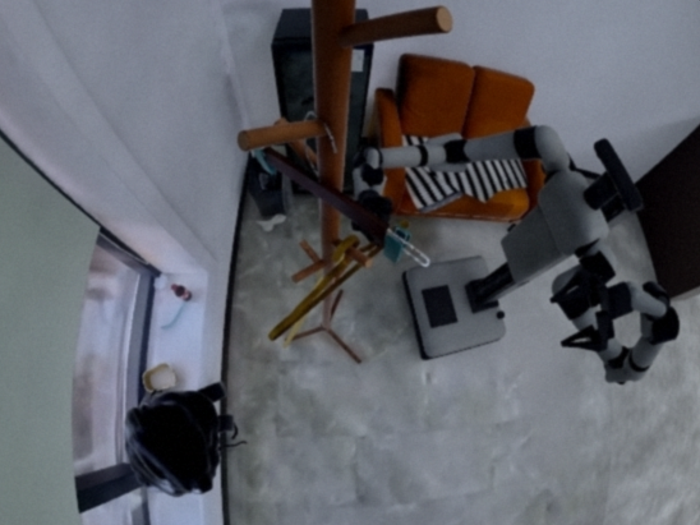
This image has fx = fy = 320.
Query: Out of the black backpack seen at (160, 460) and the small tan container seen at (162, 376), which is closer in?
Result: The black backpack
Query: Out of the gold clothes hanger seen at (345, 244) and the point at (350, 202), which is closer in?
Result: The point at (350, 202)
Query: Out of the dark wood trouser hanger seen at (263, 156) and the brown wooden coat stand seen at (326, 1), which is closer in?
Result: The brown wooden coat stand
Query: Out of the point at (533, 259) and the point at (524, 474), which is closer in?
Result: The point at (533, 259)
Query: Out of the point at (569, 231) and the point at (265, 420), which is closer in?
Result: The point at (569, 231)
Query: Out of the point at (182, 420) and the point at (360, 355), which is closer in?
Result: The point at (182, 420)
